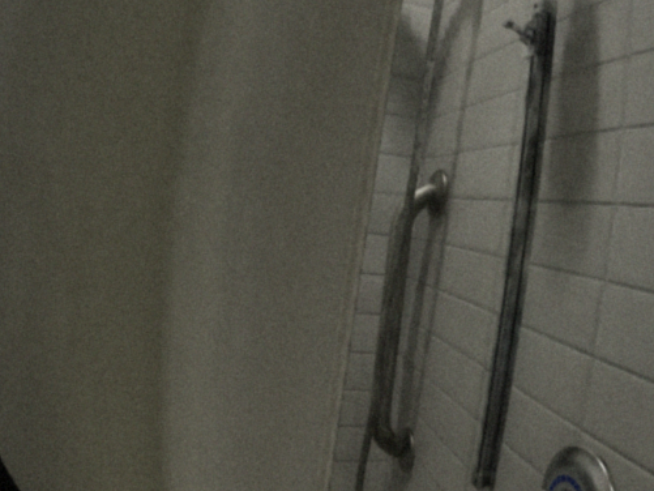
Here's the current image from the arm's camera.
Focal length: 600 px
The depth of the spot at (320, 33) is 0.19 meters.
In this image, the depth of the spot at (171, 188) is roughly 0.21 meters.
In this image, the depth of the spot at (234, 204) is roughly 0.22 meters.
